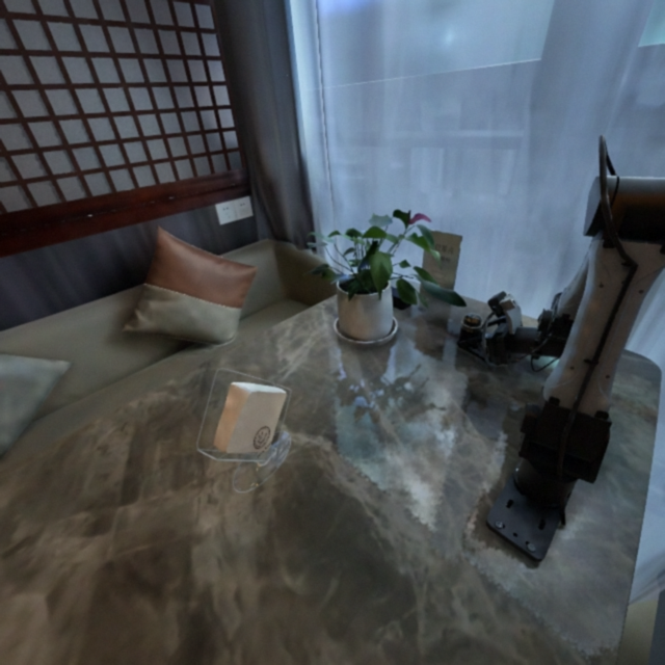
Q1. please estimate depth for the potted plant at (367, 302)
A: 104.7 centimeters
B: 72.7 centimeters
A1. B

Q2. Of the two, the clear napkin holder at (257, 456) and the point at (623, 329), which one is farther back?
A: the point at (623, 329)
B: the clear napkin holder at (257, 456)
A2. B

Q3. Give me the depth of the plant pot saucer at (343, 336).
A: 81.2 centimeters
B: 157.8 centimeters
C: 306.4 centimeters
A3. A

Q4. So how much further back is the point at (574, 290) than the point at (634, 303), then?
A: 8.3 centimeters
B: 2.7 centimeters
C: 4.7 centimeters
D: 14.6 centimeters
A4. D

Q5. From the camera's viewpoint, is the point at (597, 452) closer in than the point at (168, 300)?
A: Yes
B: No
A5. A

